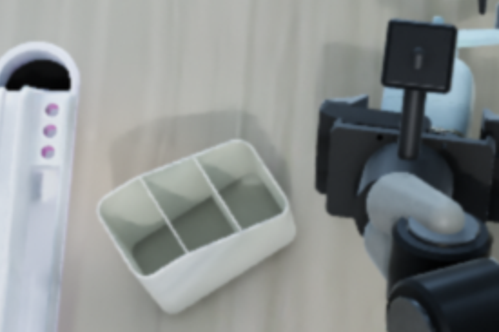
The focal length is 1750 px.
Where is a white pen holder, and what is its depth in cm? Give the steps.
Pixel: (185, 207)
Endpoints: (127, 263), (269, 173)
Size in pixels = sqrt((269 - 127)**2 + (263 - 173)**2) = 168 px
Real size ~ 11.8 cm
Depth = focal length * real size / size in pixels = 1750 * 11.8 / 168 = 122.9 cm
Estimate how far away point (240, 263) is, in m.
1.215
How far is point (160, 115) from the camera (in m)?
1.285
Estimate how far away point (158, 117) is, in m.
1.285
